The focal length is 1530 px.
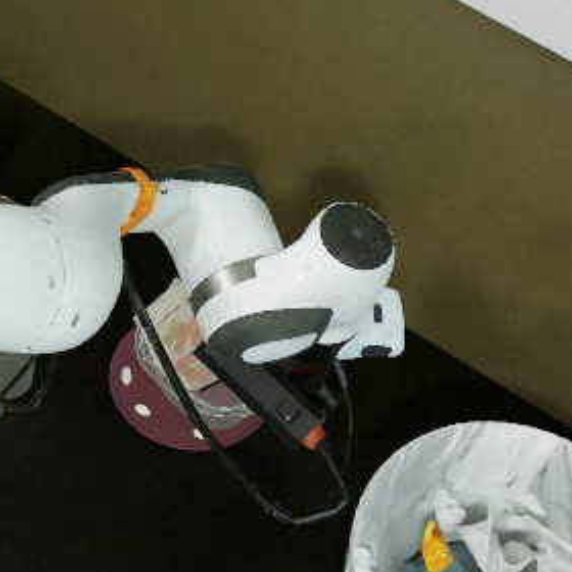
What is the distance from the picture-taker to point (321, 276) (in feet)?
4.246

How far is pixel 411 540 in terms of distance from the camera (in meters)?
1.446

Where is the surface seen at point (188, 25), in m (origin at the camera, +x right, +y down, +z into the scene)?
(-0.107, -0.286, 1.683)

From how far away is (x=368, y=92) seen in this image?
158.8cm

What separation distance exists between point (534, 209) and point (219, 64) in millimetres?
392

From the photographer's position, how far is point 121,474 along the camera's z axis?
1633 millimetres

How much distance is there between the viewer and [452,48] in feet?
4.860

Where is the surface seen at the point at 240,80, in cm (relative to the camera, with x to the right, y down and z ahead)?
(-5.1, -22.7, 169.3)

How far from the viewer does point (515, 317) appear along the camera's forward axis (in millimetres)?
1680

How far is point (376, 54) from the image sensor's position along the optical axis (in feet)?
5.070

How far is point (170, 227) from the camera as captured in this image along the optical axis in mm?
1335

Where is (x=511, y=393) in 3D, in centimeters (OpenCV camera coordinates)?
(26.1, 12.4, 176.5)

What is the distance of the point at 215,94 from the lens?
1733 millimetres
